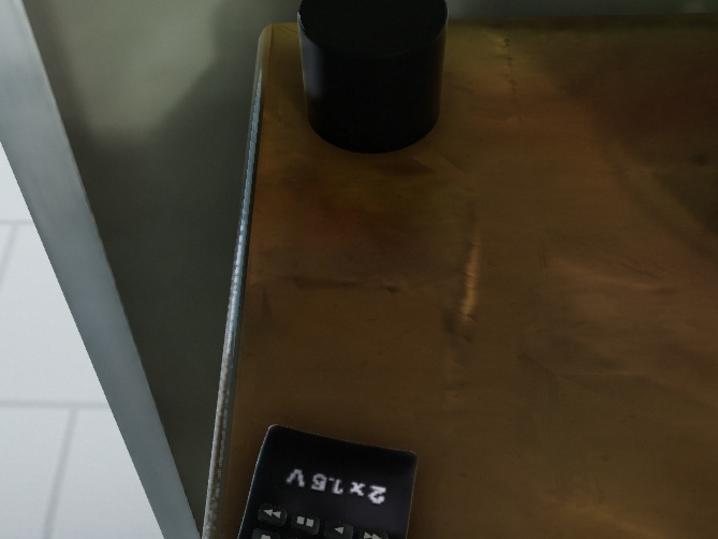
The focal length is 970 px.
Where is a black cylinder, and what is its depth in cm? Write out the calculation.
Location: (348, 84)
Edge pixels: (301, 60), (444, 60)
Apparent size = 444 − 301 = 143 px
Physical size ≈ 5.2 cm
Distance = focal length × physical size ÷ apparent size = 970 × 5.2 ÷ 143 = 35.3 cm
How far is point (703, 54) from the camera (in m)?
0.400
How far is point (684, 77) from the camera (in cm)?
39.1
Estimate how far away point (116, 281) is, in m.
0.634
